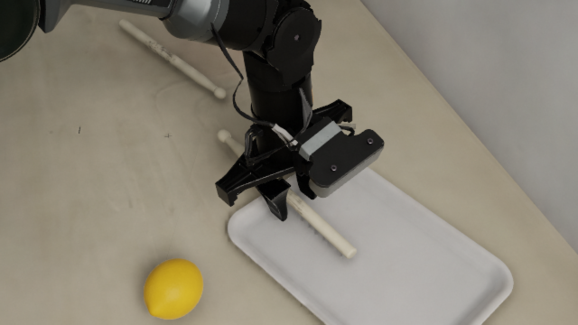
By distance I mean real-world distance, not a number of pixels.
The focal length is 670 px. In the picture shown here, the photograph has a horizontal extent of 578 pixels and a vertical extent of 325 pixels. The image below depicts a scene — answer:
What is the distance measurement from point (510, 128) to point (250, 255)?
0.356 meters

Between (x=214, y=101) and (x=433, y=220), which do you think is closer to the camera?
(x=433, y=220)

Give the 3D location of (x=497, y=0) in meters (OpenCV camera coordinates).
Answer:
(0.244, -0.190, 0.779)

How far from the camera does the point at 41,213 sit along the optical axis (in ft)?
2.320

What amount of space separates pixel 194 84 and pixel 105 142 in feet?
0.516

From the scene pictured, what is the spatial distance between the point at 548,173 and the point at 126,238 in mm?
471

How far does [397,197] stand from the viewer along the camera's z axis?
0.759 meters

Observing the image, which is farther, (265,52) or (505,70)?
(505,70)

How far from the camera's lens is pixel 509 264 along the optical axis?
0.712m

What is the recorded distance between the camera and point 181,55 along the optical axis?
0.940 metres

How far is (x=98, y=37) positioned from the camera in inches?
37.61

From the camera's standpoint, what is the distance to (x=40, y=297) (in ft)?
2.072

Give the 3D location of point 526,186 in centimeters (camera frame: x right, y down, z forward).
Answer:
(28.3, 2.8, 79.2)

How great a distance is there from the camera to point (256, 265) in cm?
68.1

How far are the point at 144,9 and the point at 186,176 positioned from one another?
0.343m

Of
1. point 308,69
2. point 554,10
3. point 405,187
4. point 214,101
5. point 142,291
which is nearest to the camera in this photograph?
point 308,69

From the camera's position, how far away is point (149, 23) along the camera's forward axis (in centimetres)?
99.3
